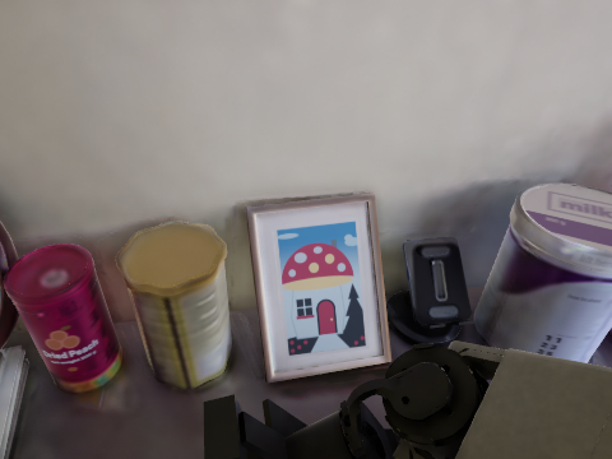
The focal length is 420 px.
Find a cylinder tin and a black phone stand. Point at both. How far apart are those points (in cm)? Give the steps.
Cylinder tin: at (184, 344), depth ≈ 43.3 cm
Black phone stand: at (435, 264), depth ≈ 50.0 cm
Gap in the image plane ≈ 29.9 cm
Depth gap = 50.0 - 43.3 = 6.7 cm
Distance = √(gap in the image plane² + depth gap²) = √(29.9² + 6.7²) = 30.6 cm
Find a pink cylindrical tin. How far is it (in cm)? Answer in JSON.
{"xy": [74, 320], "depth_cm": 41.7}
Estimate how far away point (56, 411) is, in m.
0.459
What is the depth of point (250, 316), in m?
0.564
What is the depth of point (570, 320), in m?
0.429
